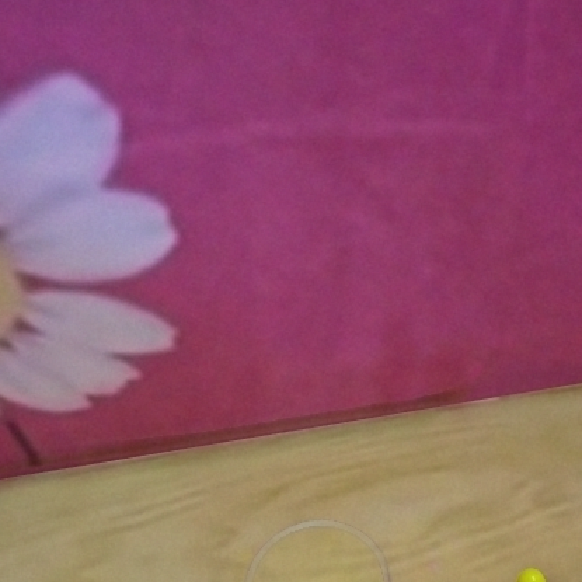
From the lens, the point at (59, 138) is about 19.9 cm away.
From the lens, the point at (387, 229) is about 24.1 cm away.
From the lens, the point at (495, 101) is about 22.6 cm away.
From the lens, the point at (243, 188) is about 22.3 cm away.
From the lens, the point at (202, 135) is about 21.0 cm away.
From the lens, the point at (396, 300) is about 25.9 cm away.
